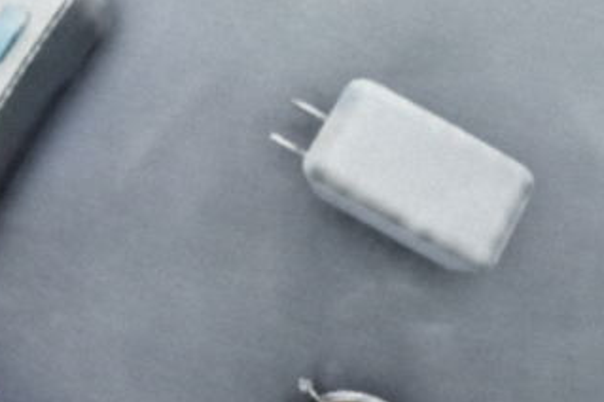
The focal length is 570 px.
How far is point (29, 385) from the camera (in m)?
0.176
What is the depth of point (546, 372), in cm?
18.3
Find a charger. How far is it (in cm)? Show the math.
Position in the image: (470, 192)
Endpoints: (324, 127), (511, 231)
Apparent span = √((511 - 324)² + (231 - 127)²) = 214 px
Real span ≈ 5.3 cm
Depth = focal length · real span / apparent span = 570 · 5.3 / 214 = 14.1 cm
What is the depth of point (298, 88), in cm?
19.4
